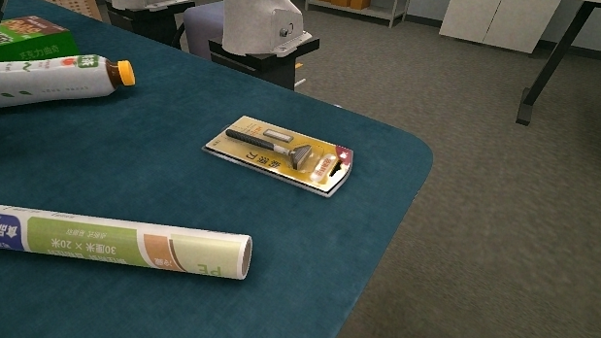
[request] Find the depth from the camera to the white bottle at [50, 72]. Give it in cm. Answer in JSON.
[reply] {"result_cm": 43.6}
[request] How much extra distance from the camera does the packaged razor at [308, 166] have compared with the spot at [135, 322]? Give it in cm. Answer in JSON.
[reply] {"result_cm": 12.7}
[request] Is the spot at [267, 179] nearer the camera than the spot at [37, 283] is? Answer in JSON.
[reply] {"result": false}
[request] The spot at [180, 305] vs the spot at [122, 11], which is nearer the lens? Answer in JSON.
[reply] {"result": "spot at [180, 305]"}
